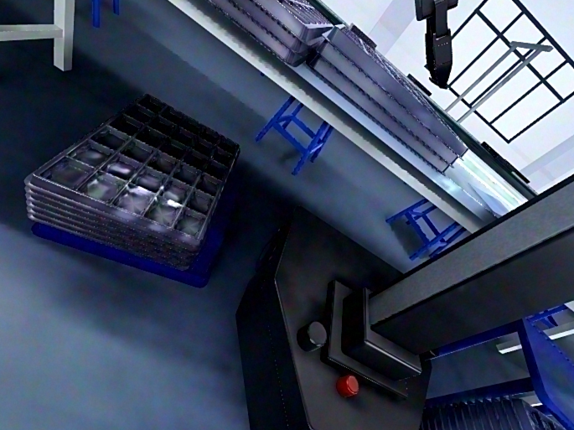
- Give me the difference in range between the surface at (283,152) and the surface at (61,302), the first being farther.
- 105.3 centimetres
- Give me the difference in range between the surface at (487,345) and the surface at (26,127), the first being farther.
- 72.4 centimetres
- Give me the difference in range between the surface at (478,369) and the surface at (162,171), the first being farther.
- 74.5 centimetres
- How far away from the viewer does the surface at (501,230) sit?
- 41.8 centimetres
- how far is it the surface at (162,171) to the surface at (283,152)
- 114.6 centimetres
